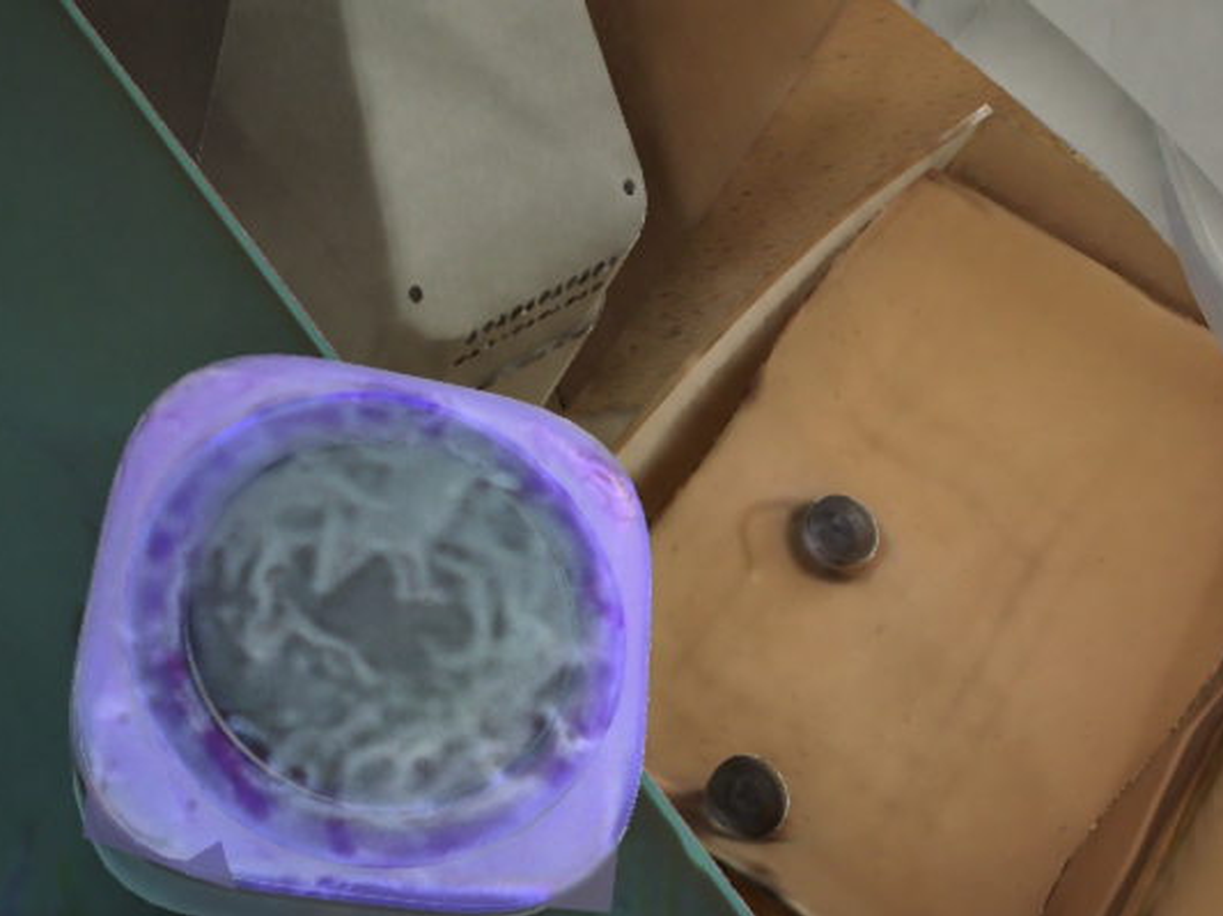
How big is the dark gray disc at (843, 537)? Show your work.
Real size ≈ 4.4 cm
Edge pixels: (812, 506), (865, 559)
Size in the image = √((865 − 812)² + (559 − 506)²) = 75 px
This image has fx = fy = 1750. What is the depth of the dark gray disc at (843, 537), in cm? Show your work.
Depth = focal length × real size ÷ size in the image = 1750 × 4.4 ÷ 75 = 102.7 cm
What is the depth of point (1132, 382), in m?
1.115
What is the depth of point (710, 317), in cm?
140.5
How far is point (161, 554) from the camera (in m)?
0.433
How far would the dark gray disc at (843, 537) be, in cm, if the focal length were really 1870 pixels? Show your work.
Depth = focal length × real size ÷ size in the image = 1870 × 4.4 ÷ 75 = 109.7 cm
